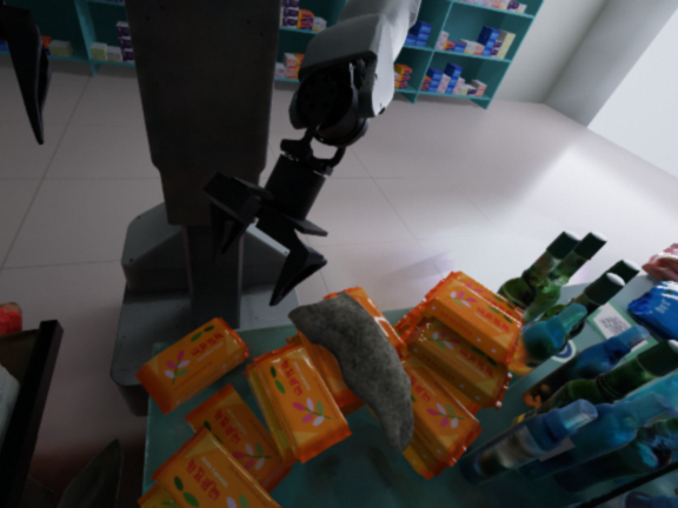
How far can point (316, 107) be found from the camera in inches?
12.56

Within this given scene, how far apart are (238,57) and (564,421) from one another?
0.555 m

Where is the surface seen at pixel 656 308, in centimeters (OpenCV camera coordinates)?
(65.6, 11.5, 76.0)

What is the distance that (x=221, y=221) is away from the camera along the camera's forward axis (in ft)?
1.209

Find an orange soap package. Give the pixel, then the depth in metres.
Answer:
(197, 363), 0.404 metres

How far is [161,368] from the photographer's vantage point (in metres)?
0.389

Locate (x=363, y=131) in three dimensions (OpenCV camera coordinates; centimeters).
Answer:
(2.4, -13.4, 36.7)

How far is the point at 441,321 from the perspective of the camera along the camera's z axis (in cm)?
47.7

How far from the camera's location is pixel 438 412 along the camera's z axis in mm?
411

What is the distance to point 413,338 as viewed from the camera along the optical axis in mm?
454

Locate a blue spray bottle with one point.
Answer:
(479, 461)

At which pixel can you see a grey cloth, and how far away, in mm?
(363, 349), 412 mm

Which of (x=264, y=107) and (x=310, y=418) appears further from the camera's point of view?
(x=264, y=107)

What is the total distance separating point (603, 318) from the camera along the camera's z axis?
0.748 meters

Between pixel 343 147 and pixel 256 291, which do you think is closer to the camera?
pixel 343 147

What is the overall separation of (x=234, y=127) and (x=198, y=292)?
1.388 ft

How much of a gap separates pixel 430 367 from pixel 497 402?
8.2 centimetres

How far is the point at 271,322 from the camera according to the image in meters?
0.953

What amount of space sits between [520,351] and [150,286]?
89.2 cm

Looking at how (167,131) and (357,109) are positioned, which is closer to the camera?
(357,109)
